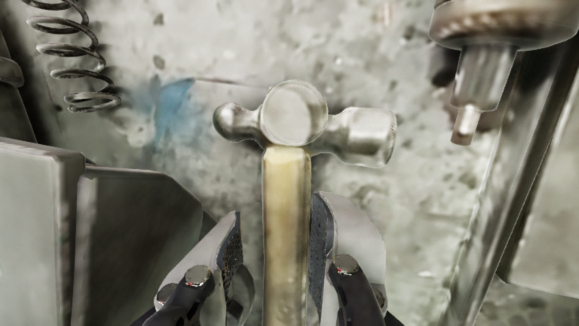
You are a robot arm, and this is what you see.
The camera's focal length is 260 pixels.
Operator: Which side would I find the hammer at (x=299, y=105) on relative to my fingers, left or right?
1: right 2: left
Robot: 1
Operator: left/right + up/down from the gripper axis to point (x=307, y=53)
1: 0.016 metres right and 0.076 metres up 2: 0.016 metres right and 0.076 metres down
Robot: 1
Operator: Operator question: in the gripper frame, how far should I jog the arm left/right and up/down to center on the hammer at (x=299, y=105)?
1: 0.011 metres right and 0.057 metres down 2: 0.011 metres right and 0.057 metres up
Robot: 2
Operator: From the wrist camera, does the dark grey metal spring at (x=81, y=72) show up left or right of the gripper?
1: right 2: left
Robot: 2
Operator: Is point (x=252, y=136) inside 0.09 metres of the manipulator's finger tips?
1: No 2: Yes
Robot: 2
